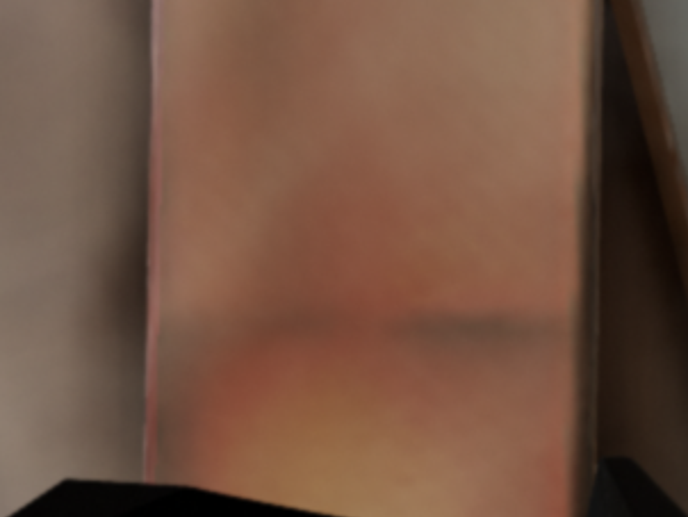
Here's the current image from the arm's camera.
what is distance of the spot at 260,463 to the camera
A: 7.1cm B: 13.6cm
B
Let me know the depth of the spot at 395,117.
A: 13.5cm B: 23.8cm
A
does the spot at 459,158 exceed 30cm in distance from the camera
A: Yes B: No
B
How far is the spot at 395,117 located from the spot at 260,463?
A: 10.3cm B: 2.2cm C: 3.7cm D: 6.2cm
C
